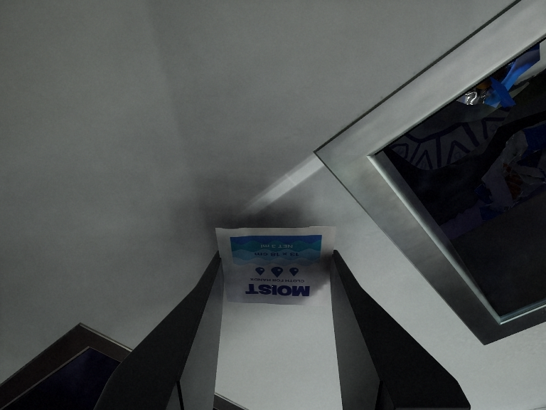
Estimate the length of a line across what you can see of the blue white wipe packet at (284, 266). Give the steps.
Actual size ≈ 5.0 cm
Edge pixels: (222, 266), (330, 266)
Size in the image = 330 - 222 = 108 px
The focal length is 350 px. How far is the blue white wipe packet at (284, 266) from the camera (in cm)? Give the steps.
Distance = focal length · actual size / size in the image = 350 · 5.0 / 108 = 16.2 cm
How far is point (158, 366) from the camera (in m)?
0.103
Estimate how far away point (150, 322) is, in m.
0.219
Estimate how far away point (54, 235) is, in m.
0.178
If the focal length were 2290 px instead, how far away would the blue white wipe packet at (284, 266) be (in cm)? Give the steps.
Distance = focal length · actual size / size in the image = 2290 · 5.0 / 108 = 106.0 cm
